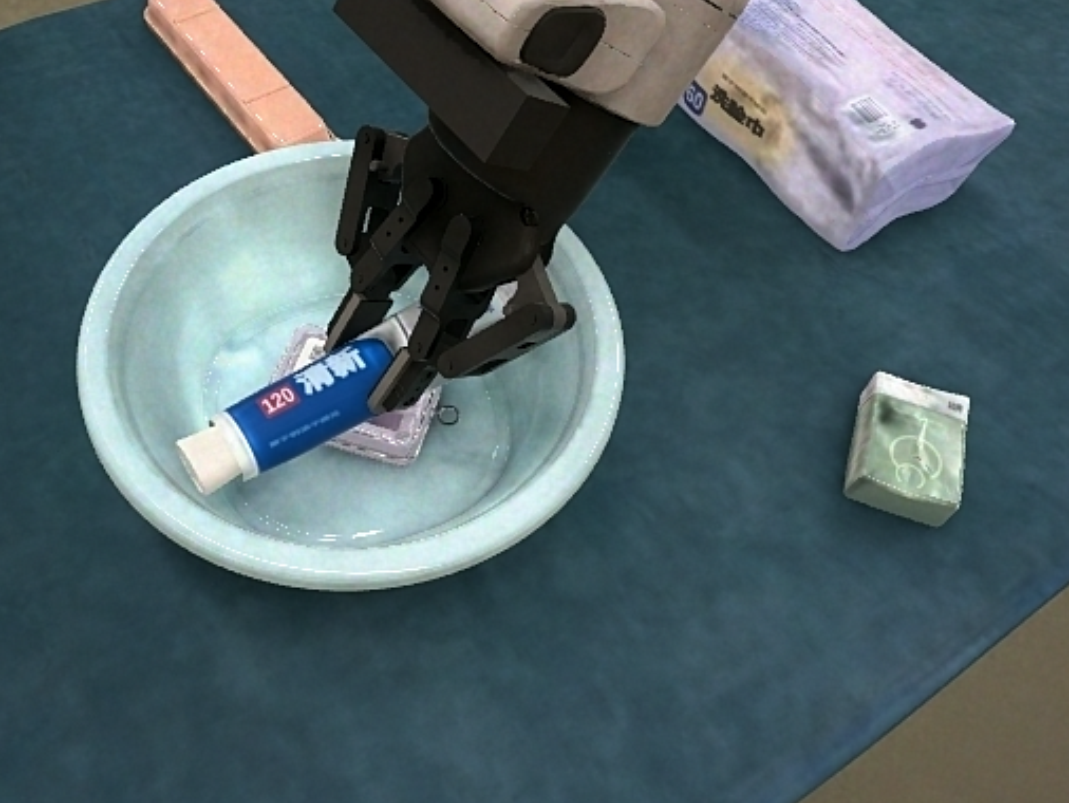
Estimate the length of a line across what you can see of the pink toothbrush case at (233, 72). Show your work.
True size ≈ 4.4 cm
Endpoints: (211, 93), (258, 50)
Size in pixels = √((258 − 211)² + (93 − 50)²) = 64 px
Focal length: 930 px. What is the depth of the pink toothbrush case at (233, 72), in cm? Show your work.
Distance = focal length × true size ÷ size in pixels = 930 × 4.4 ÷ 64 = 63.9 cm
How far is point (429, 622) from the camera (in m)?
0.457
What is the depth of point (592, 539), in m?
0.485
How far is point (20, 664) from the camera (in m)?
0.436
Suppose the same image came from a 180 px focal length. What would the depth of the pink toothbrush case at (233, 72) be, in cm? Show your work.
Distance = focal length × true size ÷ size in pixels = 180 × 4.4 ÷ 64 = 12.4 cm
